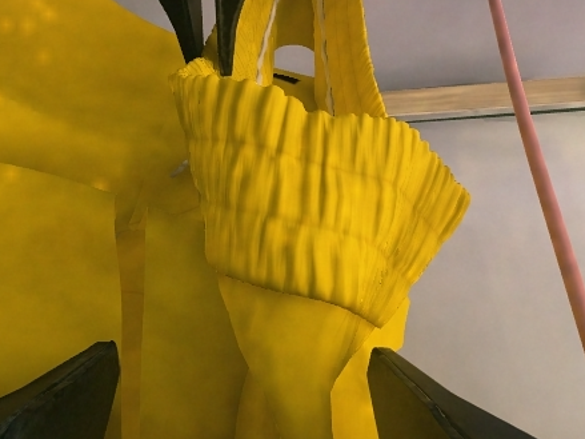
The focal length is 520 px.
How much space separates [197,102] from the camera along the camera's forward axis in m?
0.146

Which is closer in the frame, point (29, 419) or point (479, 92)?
point (29, 419)

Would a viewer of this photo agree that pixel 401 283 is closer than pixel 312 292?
No

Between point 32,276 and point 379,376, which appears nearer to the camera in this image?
point 379,376

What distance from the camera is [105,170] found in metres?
0.273

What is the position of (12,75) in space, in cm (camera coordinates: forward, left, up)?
(30.2, 16.8, 8.7)

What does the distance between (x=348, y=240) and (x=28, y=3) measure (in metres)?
0.366

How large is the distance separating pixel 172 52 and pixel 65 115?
6.61 inches

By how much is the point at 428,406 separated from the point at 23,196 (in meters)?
0.180

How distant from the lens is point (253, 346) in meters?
0.119

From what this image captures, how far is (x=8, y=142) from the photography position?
0.254 metres

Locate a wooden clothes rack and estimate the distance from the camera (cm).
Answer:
(549, 92), 52.9 cm

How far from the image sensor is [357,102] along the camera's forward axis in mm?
318

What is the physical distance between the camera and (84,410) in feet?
0.387

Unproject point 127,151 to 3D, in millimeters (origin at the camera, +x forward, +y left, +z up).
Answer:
(279, 91, 37)

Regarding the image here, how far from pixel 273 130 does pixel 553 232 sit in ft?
0.245

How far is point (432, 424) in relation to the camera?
9.8 cm

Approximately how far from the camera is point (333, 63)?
34.9 centimetres
